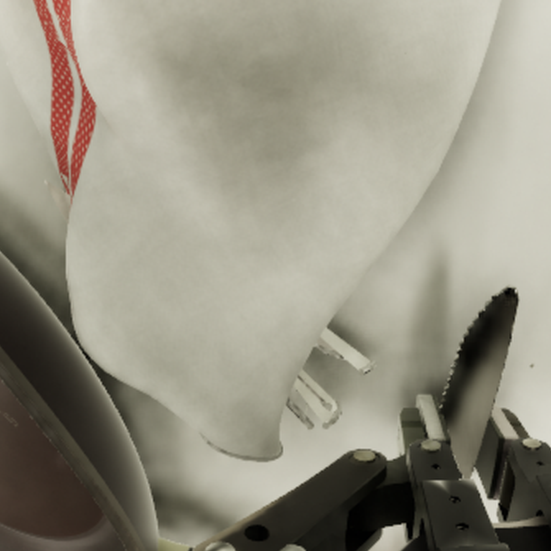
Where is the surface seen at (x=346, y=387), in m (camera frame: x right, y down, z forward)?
(0.025, 0.040, 0.164)

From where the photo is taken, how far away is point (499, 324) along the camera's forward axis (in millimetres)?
114

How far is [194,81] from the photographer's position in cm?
8.1

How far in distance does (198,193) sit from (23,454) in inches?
7.93

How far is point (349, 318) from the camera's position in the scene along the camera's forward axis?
0.500 feet

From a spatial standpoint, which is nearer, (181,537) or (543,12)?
(543,12)

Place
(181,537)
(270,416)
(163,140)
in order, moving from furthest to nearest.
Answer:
(181,537), (270,416), (163,140)

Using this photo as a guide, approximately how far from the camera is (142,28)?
73mm

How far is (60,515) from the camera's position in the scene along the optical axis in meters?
0.240

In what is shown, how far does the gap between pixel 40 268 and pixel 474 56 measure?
164 mm

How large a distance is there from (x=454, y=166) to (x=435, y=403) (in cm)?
7.7

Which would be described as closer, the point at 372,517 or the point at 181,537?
the point at 372,517

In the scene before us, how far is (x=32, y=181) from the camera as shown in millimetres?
154

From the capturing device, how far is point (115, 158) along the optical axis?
10.8cm

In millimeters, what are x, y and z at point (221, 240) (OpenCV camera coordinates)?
(-13, -8, 110)

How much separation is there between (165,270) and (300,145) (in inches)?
1.67

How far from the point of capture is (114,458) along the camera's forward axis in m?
0.144

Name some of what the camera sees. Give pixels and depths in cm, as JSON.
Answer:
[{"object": "knife", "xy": [466, 393], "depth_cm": 12.8}]
